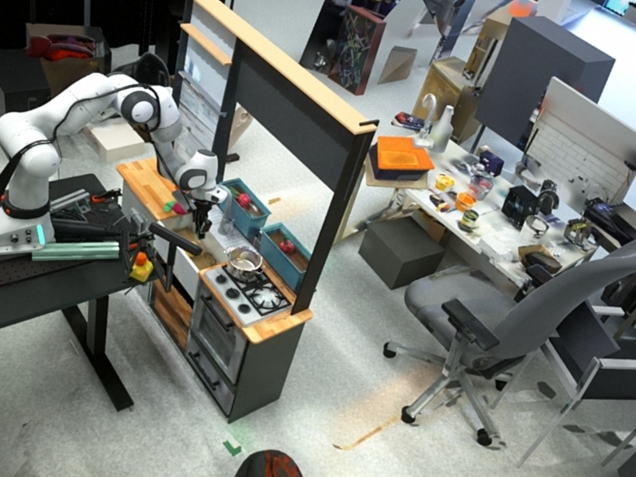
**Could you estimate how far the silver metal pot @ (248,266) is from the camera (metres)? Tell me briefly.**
Its depth is about 2.39m.

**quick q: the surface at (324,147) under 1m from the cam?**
No

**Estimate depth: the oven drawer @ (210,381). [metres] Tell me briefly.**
Around 2.47m.

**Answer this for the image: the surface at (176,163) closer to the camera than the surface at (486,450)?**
Yes

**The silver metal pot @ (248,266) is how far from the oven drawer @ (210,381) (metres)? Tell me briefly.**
0.49m or so.

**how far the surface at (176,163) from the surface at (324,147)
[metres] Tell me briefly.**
That's roughly 0.56m.

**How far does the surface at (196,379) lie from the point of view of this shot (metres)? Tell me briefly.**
2.67m from the camera.

